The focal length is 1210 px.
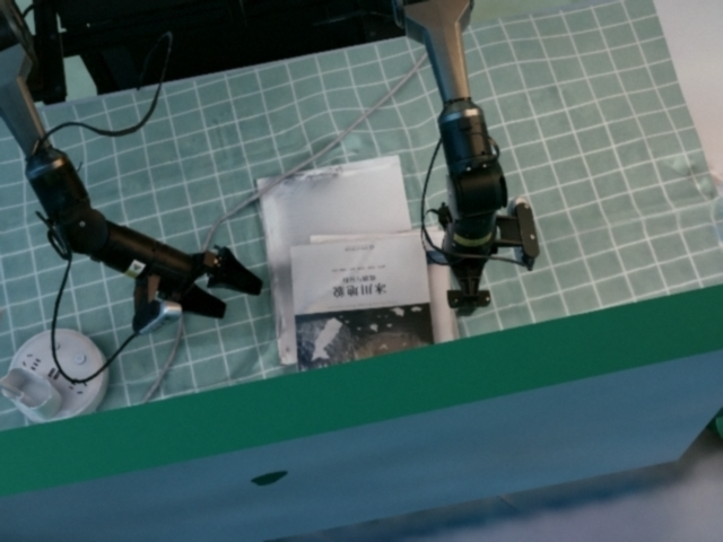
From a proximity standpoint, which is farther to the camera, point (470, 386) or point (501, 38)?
point (501, 38)

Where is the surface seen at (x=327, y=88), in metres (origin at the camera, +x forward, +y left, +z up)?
(1.817, 0.052, 0.275)

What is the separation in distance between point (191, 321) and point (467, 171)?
1.617ft

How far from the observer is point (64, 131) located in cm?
182.0

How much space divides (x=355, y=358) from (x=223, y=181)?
0.350 m

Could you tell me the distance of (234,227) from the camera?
1744 mm

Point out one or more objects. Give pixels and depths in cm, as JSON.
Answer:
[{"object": "green cloth", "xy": [382, 399], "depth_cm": 101.8}]

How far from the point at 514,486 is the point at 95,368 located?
58.6 cm

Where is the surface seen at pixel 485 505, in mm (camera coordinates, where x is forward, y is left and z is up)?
(1579, -162, -306)

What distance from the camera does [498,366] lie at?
1021 mm

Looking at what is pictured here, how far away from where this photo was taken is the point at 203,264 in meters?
1.513

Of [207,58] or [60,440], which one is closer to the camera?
[60,440]

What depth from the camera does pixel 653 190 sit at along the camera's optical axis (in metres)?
1.722

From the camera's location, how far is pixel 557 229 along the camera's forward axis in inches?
67.34

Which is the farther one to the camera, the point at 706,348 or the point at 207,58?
the point at 207,58

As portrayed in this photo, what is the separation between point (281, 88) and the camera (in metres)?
1.822

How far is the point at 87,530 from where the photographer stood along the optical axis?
131.9 cm

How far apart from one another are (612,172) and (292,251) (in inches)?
18.72
